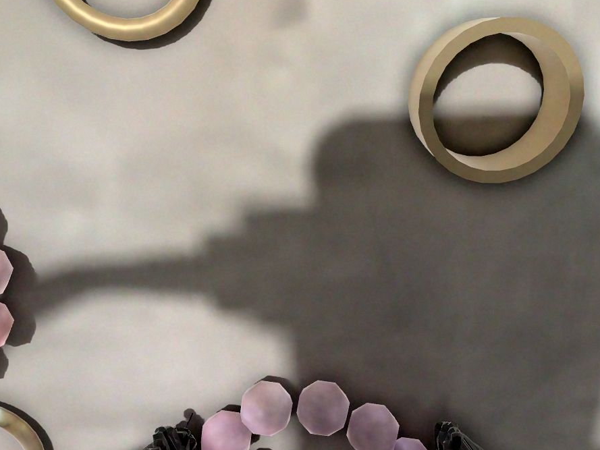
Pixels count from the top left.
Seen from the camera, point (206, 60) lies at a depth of 7 centimetres.
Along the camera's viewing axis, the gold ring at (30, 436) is 9 centimetres out.
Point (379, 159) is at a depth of 8 centimetres.
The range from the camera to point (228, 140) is 8 centimetres.
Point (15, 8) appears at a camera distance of 7 centimetres.
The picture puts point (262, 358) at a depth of 9 centimetres.
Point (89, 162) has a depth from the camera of 8 centimetres.
